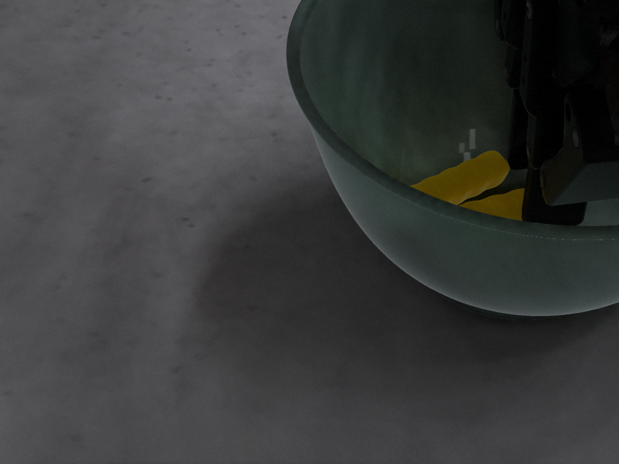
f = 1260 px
Q1. What is the direct line distance between the spot at [312, 433] and the spot at [183, 230], in mm? Just the number.
A1. 104

Q2. Camera distance of the spot at [8, 100], in mm? Just the number.
A2. 523

Q3. Say whether the spot at [193, 36] sits closer to the lens than the spot at [292, 463] does.
A3. no

Q4. Is the spot at [133, 120] out past 900 millimetres from the camera?
A4. no

Q5. Which one is more in the foreground, the spot at [111, 235] or the spot at [312, 433]?
A5. spot at [312, 433]

Q6. So how far away from us is the spot at [183, 230] in this picture, in mm? Just the number.
A6. 471

